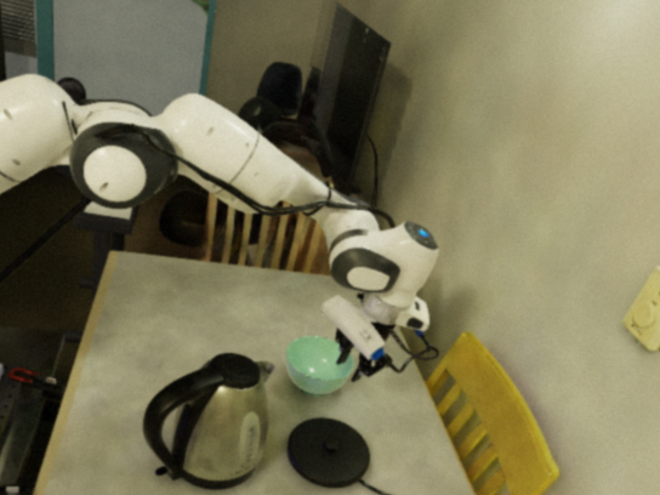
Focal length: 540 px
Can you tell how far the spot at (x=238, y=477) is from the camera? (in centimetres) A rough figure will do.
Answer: approximately 89 centimetres
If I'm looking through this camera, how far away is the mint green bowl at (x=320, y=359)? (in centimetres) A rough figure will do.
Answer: approximately 122 centimetres
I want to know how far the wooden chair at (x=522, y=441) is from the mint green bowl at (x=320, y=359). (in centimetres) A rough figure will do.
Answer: approximately 46 centimetres
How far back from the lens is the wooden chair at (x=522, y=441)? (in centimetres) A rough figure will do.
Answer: approximately 100 centimetres
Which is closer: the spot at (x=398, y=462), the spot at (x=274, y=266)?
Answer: the spot at (x=398, y=462)
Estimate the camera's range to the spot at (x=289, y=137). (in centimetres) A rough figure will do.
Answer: approximately 239 centimetres
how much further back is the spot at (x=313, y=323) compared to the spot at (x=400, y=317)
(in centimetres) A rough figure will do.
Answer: approximately 43 centimetres
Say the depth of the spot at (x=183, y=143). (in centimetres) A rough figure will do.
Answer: approximately 73 centimetres
